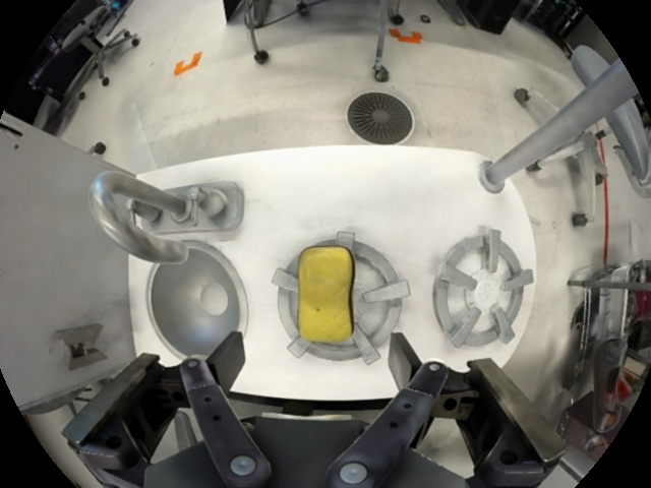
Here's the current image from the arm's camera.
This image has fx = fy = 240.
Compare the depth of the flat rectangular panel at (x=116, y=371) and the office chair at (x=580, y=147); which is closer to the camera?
The flat rectangular panel, by the look of it.
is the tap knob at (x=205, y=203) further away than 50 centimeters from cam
No
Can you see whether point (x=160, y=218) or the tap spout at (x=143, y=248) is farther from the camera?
It would be point (x=160, y=218).
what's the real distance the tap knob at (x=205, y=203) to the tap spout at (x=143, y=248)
My estimate is 10.3 centimeters.
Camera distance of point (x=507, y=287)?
Estimated at 21.7 centimeters.
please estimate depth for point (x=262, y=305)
25.7 centimeters, roughly.
